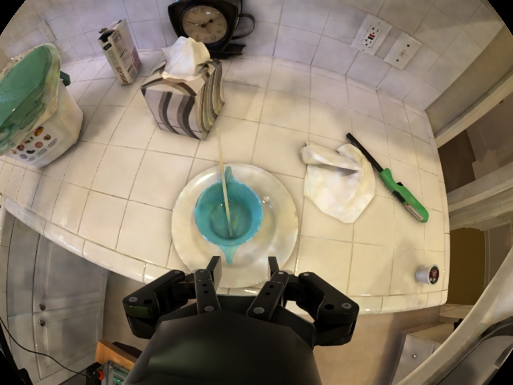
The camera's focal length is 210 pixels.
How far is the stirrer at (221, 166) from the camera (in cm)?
32.5
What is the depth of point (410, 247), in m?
0.373
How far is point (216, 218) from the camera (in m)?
0.345
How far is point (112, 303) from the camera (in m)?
1.028
